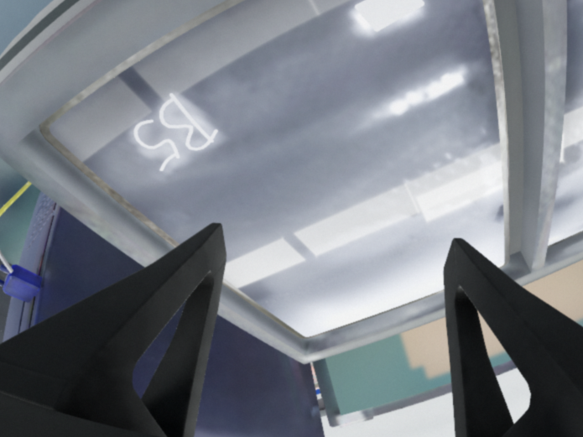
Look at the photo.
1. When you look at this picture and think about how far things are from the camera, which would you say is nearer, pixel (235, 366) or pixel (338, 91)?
Pixel (338, 91), it seems.
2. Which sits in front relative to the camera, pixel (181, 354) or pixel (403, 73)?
Closer: pixel (181, 354)
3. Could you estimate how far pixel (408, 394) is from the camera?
Looks like 508 mm.
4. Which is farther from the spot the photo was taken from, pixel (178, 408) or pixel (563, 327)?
Pixel (178, 408) is deeper.
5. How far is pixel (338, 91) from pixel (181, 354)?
That's roughly 106 mm.
